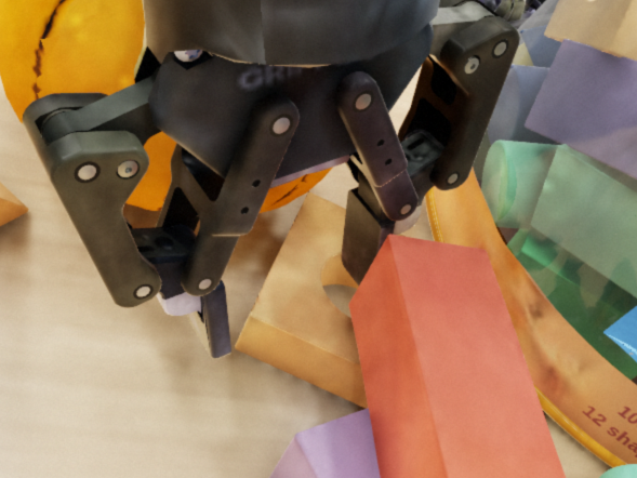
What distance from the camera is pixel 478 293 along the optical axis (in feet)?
0.83

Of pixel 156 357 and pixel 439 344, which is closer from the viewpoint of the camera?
pixel 439 344

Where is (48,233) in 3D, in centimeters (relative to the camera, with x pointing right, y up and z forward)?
(-10.1, 0.2, 30.5)

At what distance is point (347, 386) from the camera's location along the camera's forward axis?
29.4cm

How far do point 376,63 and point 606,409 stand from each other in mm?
176

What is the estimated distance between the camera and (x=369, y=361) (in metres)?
0.26

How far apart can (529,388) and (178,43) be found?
13.5cm

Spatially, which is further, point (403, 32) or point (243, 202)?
point (243, 202)

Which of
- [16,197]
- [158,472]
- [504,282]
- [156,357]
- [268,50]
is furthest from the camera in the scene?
[504,282]

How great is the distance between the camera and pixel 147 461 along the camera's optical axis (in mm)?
256

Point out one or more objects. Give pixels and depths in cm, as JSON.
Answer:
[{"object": "red block", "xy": [437, 354], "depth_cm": 22.8}, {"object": "purple triangle", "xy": [321, 475], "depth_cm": 22.9}]

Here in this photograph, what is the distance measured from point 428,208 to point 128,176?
20.9cm

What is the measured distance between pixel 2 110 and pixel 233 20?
0.665 ft

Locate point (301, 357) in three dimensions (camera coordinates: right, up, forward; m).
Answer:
(-0.006, -0.043, 0.291)

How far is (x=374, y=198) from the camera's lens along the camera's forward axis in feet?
0.89

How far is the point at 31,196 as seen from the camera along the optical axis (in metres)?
0.31

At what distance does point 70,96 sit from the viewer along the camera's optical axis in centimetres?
20.5

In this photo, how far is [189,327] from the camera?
29.8 centimetres
